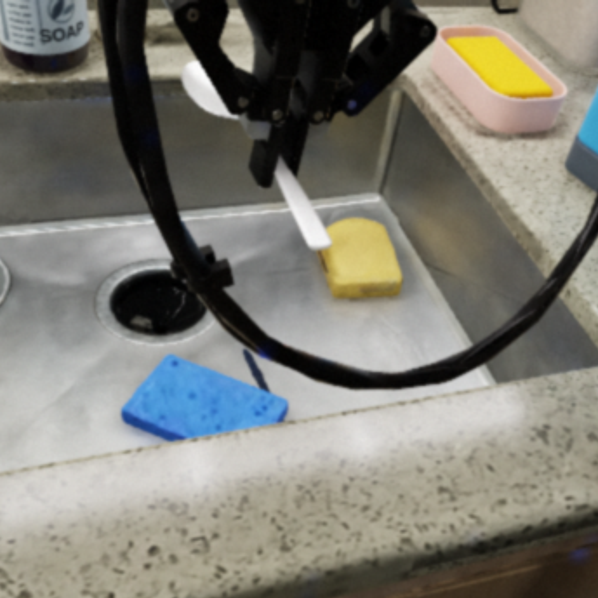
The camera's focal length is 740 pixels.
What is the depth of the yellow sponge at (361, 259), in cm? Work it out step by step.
Real size ≈ 7.4 cm
Opposite edges: (323, 271), (394, 249)
Apparent size = sqrt((394 - 323)^2 + (271 - 249)^2) = 74 px
Depth = focal length * real size / apparent size = 740 * 7.4 / 74 = 74.0 cm
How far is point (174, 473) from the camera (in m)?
0.363
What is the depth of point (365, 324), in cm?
68.4
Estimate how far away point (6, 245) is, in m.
0.701
